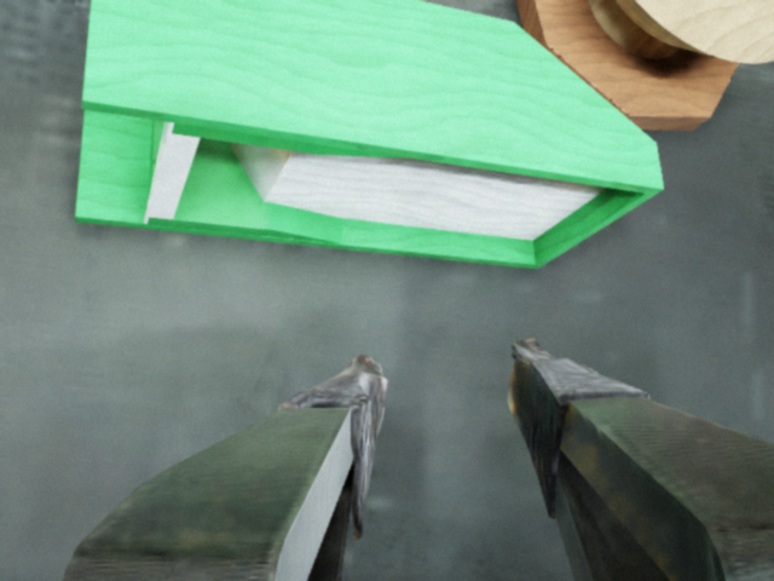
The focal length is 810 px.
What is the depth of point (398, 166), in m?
0.198
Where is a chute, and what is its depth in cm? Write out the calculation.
Position in the image: (486, 131)
Edge pixels: (82, 94), (657, 153)
Size in pixels = √((657 − 82)² + (153 − 94)²) = 578 px
Physical size ≈ 13.2 cm
Depth = focal length × physical size ÷ size in pixels = 810 × 13.2 ÷ 578 = 18.5 cm
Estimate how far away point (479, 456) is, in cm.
22.3
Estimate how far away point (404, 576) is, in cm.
20.5
